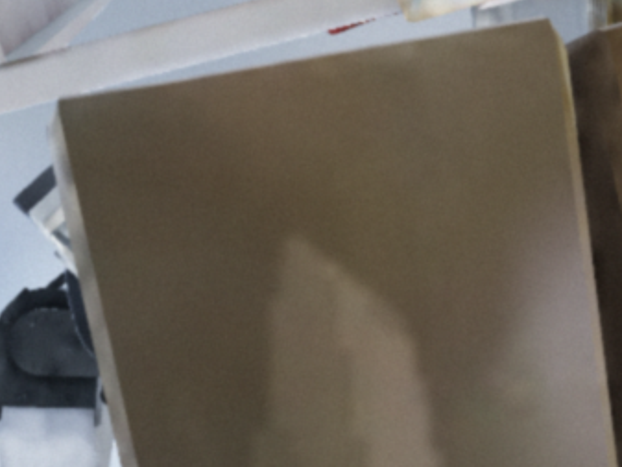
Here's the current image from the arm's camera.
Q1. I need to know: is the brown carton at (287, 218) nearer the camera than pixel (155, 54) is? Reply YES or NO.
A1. YES

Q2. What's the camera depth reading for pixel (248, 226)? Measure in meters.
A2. around 0.080 meters

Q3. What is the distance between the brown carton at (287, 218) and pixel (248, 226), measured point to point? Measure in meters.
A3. around 0.005 meters

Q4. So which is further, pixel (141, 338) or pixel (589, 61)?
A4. pixel (589, 61)

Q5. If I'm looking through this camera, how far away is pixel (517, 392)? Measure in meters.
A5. around 0.084 meters

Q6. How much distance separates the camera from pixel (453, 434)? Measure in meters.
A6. around 0.084 meters

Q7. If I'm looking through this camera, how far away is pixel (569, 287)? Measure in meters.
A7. around 0.085 meters

